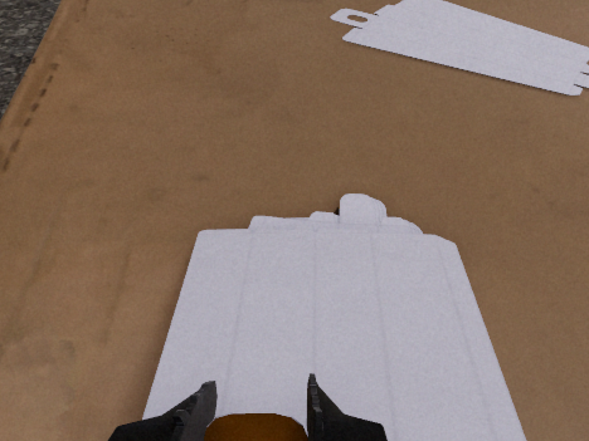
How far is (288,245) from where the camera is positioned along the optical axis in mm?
287

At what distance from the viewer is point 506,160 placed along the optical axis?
386mm

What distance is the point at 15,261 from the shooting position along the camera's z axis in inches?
11.82

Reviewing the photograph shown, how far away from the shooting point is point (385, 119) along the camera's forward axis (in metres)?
0.422

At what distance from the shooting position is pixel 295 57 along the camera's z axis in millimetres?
492

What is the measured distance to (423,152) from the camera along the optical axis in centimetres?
39.2

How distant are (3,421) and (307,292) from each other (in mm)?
143

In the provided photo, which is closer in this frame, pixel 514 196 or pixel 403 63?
pixel 514 196

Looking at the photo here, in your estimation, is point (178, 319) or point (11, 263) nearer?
point (178, 319)

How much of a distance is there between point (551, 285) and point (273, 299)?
0.171 meters

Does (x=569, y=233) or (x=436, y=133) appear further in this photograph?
(x=436, y=133)

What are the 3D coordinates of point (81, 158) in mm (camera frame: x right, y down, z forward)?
(-143, -41, 370)

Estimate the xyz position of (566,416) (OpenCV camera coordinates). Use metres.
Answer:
(0.123, 0.089, 0.246)

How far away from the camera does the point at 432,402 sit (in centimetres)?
15.2

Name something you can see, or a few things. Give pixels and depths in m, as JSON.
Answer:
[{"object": "carton blank", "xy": [423, 28], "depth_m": 0.533}]

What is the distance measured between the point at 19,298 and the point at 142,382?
0.277 feet

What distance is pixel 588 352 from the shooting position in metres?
0.271

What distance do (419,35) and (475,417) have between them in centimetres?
44.5
